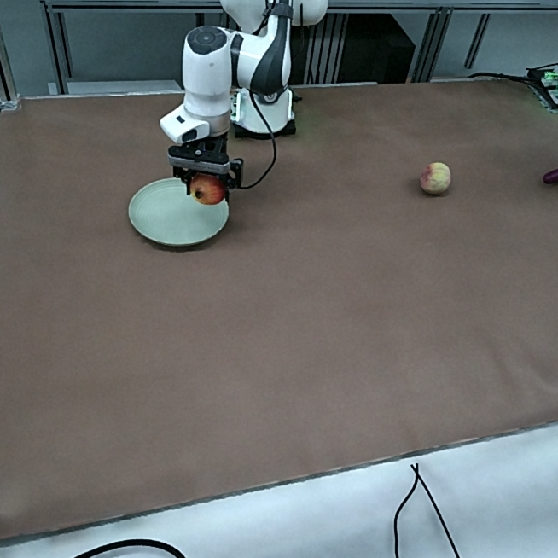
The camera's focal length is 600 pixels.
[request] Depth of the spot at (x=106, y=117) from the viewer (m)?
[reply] Maybe 1.65 metres.
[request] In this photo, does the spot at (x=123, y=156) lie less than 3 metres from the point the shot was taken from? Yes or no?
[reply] Yes.
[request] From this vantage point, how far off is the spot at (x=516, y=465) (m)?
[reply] It's roughly 1.09 metres from the lens.
